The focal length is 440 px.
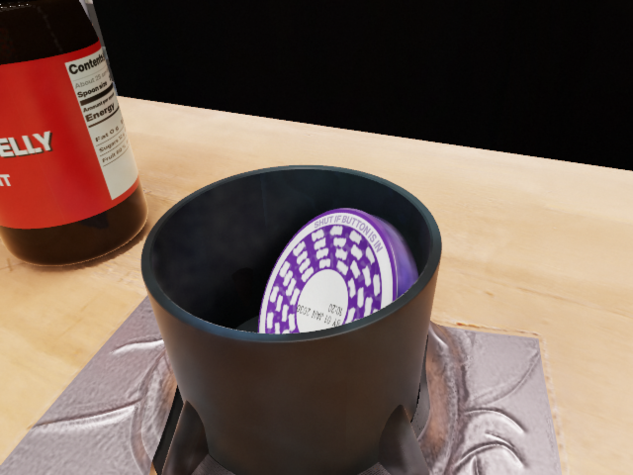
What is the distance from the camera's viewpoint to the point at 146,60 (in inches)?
29.32

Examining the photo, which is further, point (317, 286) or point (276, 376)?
point (317, 286)

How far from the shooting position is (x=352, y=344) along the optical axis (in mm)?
91

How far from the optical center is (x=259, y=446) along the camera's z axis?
0.11 m

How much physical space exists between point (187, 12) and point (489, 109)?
478mm

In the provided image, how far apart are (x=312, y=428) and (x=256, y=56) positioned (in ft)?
2.13

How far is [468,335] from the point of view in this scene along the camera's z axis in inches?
6.83

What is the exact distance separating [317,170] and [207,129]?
0.25 metres

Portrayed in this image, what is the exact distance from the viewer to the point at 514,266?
20.8 cm

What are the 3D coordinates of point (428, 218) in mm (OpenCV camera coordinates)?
(31, -5, 121)

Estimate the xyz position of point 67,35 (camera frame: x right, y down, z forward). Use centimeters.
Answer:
(-9.9, -8.1, 17.5)

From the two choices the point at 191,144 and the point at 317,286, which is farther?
the point at 191,144

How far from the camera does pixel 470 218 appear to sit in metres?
0.24

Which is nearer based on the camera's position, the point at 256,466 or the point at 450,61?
the point at 256,466

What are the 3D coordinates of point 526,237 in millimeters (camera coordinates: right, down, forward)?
(109, 0, 227)

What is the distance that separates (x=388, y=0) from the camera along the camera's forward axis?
0.51 meters

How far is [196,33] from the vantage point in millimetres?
692

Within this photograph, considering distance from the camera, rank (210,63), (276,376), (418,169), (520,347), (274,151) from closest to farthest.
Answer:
(276,376)
(520,347)
(418,169)
(274,151)
(210,63)

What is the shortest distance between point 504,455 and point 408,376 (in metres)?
0.05

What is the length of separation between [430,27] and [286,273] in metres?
0.45

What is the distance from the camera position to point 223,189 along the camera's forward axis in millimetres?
145

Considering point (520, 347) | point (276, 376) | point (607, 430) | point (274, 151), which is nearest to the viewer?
point (276, 376)

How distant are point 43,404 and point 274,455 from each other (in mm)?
96
